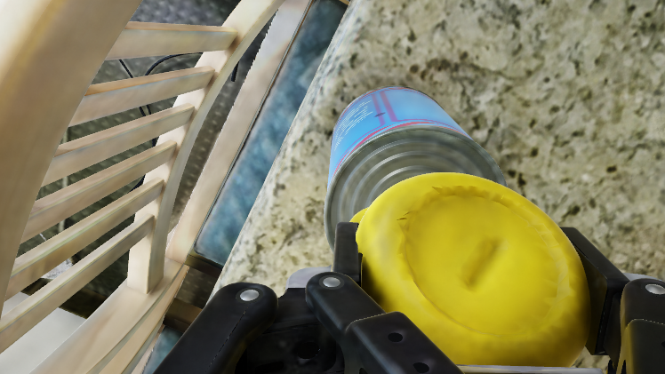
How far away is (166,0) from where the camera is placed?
1.21m

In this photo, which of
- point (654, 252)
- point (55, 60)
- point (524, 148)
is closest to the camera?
point (55, 60)

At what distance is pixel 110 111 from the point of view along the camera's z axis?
35.4 cm

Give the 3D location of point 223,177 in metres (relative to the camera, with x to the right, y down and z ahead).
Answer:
(-0.140, -0.013, 0.674)

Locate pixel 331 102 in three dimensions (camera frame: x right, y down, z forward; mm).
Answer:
(-1, -50, 308)

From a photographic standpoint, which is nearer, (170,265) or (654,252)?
(654,252)

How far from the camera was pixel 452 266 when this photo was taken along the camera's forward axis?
137mm

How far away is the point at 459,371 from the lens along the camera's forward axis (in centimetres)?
8.5

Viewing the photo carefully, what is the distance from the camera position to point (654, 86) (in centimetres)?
30.1

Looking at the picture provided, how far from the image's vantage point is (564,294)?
0.437ft

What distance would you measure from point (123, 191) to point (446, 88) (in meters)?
1.23

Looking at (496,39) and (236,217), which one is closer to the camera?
(496,39)

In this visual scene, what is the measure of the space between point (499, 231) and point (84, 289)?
1530mm

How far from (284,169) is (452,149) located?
0.14 m

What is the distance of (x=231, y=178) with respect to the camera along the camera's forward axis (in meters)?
0.69

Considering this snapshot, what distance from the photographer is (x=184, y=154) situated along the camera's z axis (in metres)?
0.59

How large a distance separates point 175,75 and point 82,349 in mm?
282

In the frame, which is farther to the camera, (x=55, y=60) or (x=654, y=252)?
(x=654, y=252)

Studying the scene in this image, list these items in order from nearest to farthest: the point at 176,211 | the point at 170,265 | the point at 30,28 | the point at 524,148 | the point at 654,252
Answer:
the point at 30,28 → the point at 524,148 → the point at 654,252 → the point at 170,265 → the point at 176,211

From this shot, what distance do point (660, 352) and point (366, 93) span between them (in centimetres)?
23.1

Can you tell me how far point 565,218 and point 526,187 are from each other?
0.03 meters

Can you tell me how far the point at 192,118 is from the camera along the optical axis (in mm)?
556

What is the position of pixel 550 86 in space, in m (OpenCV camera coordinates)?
(0.127, -0.058, 0.303)
